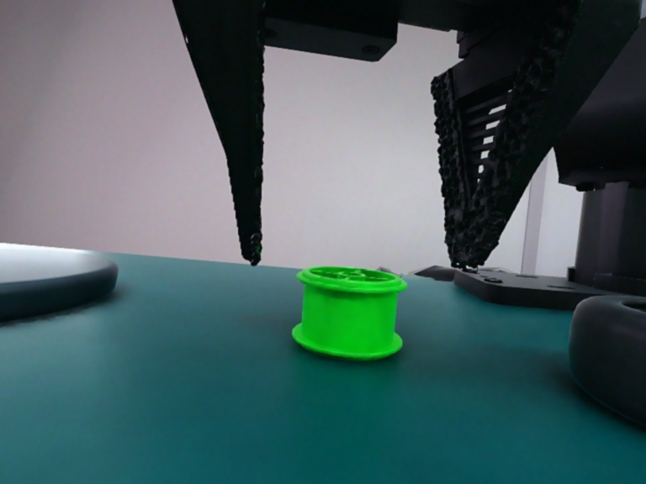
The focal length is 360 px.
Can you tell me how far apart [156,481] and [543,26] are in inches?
5.17

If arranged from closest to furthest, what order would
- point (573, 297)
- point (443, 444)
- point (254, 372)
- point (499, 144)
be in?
point (443, 444), point (254, 372), point (499, 144), point (573, 297)

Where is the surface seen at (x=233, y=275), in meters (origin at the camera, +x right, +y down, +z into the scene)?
(-0.056, 0.021, 0.225)

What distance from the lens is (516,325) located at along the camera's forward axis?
153 millimetres

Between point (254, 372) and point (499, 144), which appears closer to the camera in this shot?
point (254, 372)

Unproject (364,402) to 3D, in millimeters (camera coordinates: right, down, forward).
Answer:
(9, 34, 78)

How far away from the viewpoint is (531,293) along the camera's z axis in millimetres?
191

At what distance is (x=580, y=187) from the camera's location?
0.240 m

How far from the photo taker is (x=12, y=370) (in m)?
0.080

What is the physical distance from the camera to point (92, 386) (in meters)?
0.076

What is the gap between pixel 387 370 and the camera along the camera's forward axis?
9.5 centimetres

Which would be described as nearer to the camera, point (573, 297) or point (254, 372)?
point (254, 372)

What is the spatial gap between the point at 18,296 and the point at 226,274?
12.2 centimetres

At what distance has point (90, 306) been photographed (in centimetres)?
13.4

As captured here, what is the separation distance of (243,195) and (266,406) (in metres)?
0.049

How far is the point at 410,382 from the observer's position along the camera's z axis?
0.089 metres

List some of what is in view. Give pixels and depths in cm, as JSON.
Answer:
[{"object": "green hub", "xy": [351, 331], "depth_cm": 9.9}, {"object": "round grey disc", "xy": [39, 291], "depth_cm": 11.3}]

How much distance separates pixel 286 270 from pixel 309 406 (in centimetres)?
18.7
